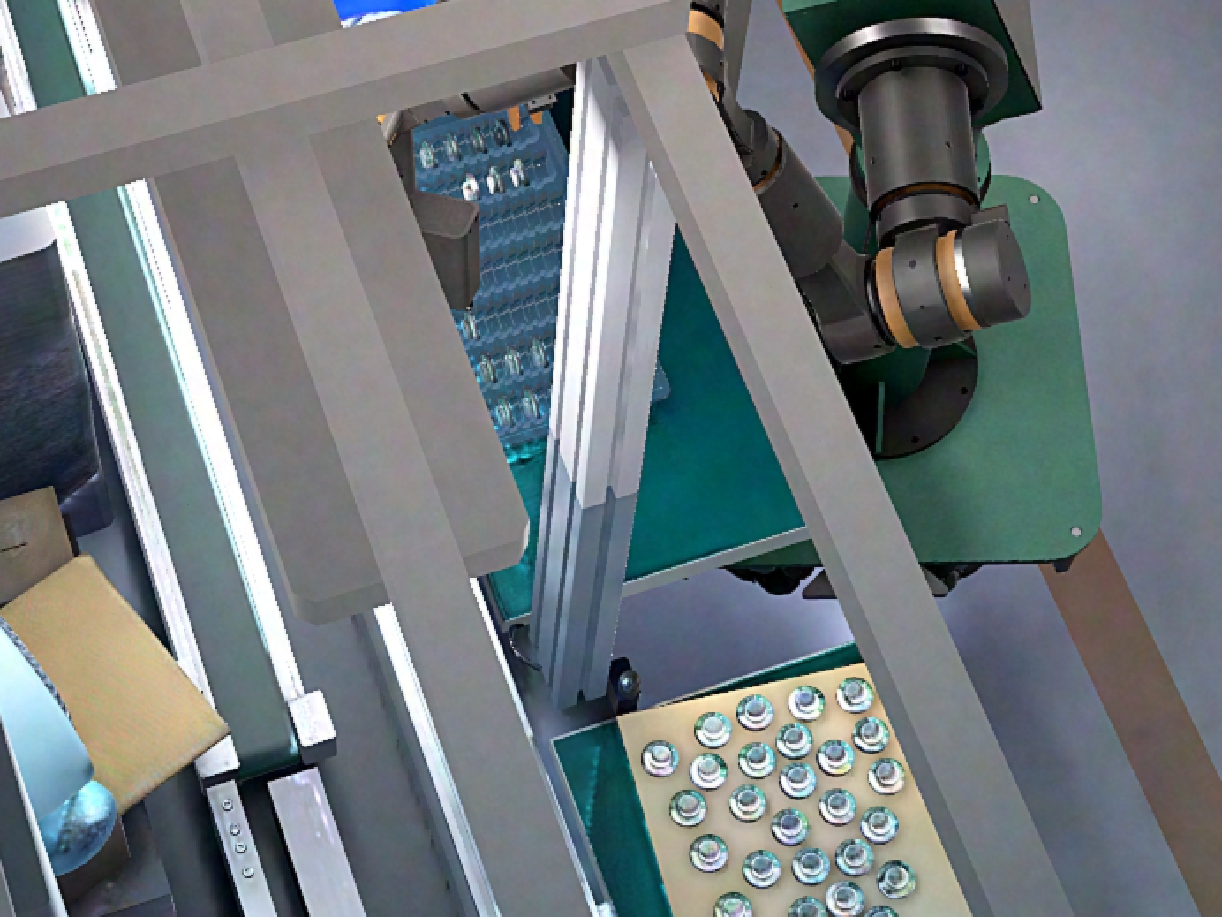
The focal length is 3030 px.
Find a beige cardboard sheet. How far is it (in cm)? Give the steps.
Pixel: (922, 840)
Opposite edges: (765, 683), (812, 897)
Apparent size = √((812 - 765)² + (897 - 683)²) = 219 px
Physical size ≈ 19.6 cm
Depth = focal length · physical size / apparent size = 3030 · 19.6 / 219 = 271.2 cm
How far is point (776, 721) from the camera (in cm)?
267.8
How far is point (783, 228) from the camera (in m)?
2.371
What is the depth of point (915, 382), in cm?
341.3
